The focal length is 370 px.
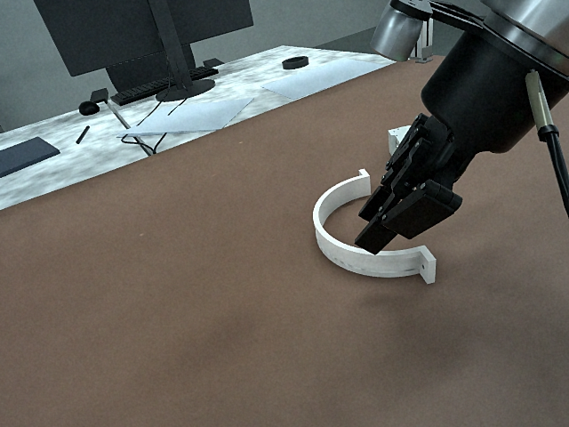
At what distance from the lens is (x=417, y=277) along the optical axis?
35.6 centimetres

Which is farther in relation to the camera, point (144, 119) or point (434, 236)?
point (144, 119)

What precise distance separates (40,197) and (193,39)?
72.8 cm

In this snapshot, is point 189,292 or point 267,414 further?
point 189,292

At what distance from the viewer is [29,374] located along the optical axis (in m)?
0.345

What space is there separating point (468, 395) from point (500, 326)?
70mm

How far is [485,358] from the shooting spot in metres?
0.277

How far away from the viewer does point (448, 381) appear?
10.56 inches

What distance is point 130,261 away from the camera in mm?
467

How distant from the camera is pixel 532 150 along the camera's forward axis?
505 mm

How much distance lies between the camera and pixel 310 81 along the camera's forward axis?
1019 mm

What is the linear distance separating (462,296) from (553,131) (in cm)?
19.2

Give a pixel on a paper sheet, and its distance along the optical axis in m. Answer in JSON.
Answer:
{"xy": [184, 120], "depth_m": 0.916}

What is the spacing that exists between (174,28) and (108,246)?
85.5 centimetres

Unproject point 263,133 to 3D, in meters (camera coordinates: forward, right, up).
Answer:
(0.746, -0.042, 0.161)

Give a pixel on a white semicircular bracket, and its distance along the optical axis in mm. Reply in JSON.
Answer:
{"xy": [385, 260], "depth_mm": 353}

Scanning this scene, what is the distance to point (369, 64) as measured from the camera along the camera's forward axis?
1.051 meters

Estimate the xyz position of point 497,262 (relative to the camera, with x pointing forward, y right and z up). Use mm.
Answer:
(352, 204, -47)

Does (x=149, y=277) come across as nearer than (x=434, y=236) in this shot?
No
